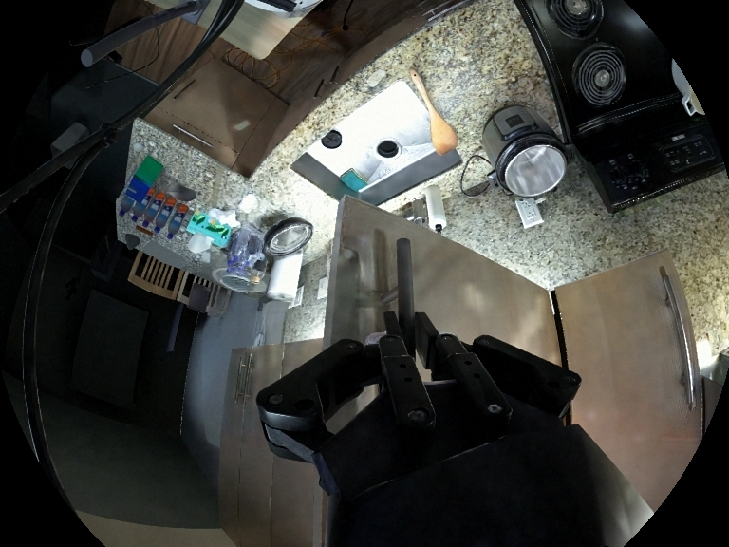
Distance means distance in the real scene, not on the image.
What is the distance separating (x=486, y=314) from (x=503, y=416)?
206 mm

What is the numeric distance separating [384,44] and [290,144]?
498 millimetres

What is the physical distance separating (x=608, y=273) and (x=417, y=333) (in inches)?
15.95

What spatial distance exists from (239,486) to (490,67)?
1.681 metres

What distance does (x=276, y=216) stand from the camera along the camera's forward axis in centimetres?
115.0

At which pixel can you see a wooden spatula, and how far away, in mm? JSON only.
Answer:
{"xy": [440, 136], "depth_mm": 728}

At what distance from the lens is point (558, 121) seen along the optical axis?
1.911ft

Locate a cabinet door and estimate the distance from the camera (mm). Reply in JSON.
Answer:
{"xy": [232, 124], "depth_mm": 967}

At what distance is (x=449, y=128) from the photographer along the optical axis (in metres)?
0.700

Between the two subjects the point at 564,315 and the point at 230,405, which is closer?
the point at 564,315

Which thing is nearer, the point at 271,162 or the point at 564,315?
the point at 564,315

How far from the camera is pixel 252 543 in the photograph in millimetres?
539

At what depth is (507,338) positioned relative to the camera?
0.837 ft

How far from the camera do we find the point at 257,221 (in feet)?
3.901

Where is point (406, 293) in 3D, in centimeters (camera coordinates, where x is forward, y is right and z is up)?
(16.2, 2.7, -1.3)

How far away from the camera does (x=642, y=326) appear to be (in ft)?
0.753

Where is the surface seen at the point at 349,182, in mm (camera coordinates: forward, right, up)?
(1129, -67, 412)

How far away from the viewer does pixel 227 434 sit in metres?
0.912
